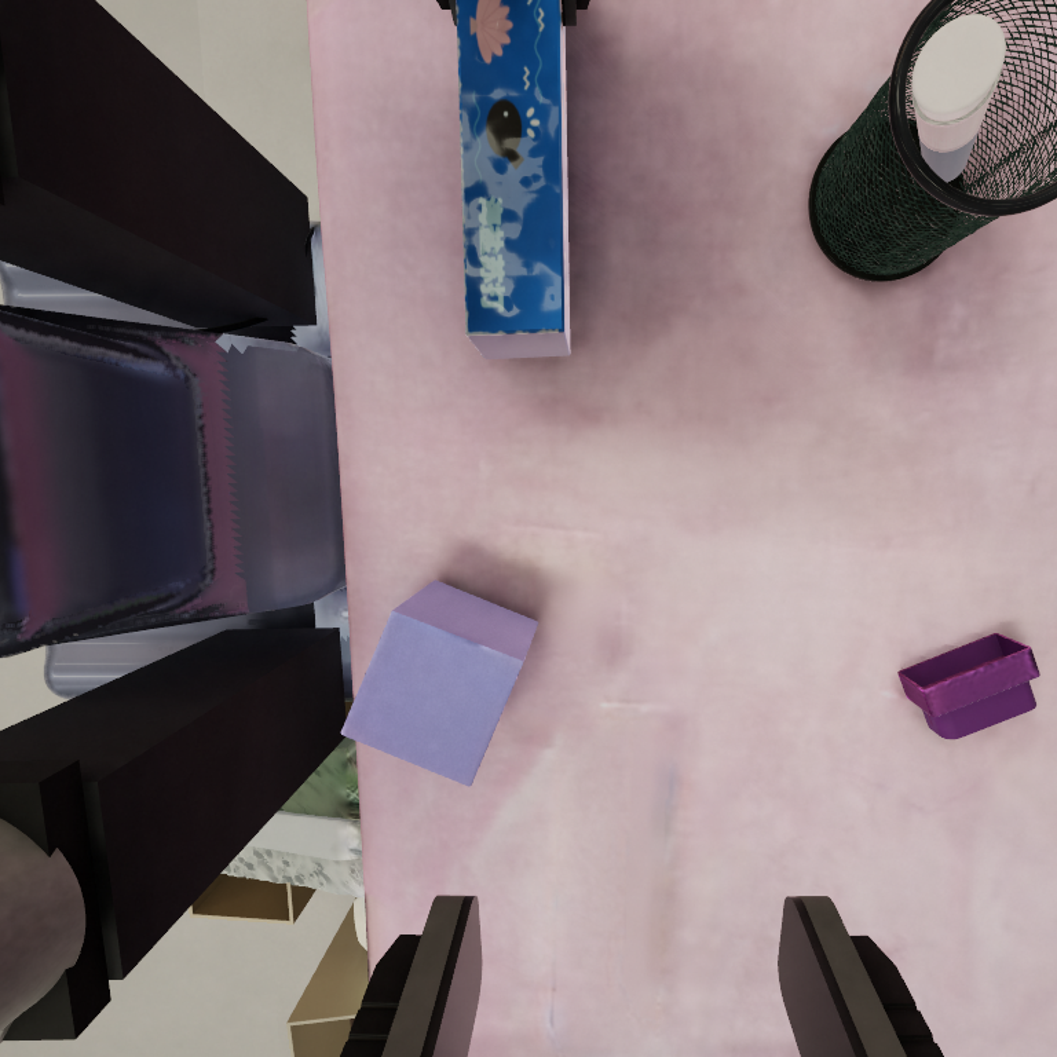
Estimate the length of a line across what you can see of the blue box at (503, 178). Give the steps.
True size ≈ 4.7 cm
Edge pixels: (461, 180), (566, 177)
Apparent size = √((566 - 461)² + (180 - 177)²) = 105 px
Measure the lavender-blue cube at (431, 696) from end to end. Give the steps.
True size ≈ 9.4 cm
Edge pixels: (405, 760), (474, 596)
Apparent size = √((474 - 405)² + (760 - 596)²) = 178 px
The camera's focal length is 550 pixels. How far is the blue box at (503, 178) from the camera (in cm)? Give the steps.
Depth = focal length × true size / apparent size = 550 × 4.7 / 105 = 24.6 cm
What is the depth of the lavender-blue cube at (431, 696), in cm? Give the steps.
Depth = focal length × true size / apparent size = 550 × 9.4 / 178 = 29.0 cm
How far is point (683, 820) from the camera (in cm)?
35.0
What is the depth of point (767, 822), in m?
0.35
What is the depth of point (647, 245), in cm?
31.0
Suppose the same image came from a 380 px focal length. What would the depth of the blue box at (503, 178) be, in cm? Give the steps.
Depth = focal length × true size / apparent size = 380 × 4.7 / 105 = 17.0 cm
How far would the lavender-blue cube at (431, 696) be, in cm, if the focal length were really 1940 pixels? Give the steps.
Depth = focal length × true size / apparent size = 1940 × 9.4 / 178 = 102.4 cm
